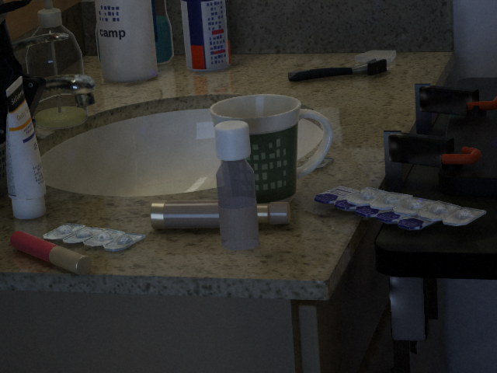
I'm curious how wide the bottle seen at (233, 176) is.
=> 0.04 metres
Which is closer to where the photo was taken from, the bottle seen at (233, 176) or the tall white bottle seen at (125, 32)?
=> The bottle
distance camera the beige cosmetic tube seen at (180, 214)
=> 1.51 metres
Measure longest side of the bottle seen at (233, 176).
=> 0.09 metres
